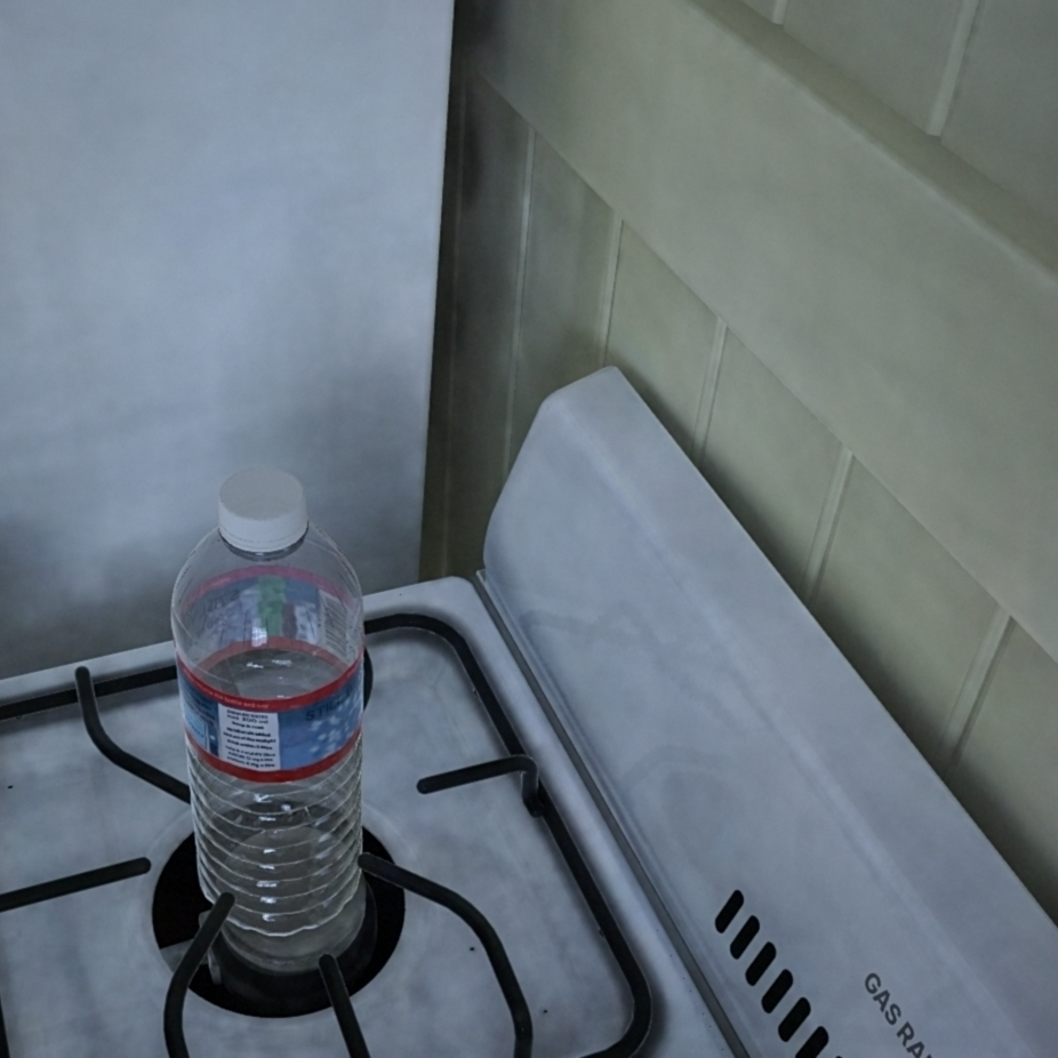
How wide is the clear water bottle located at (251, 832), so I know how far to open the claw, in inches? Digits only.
2.4
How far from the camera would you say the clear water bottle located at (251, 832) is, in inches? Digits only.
20.3
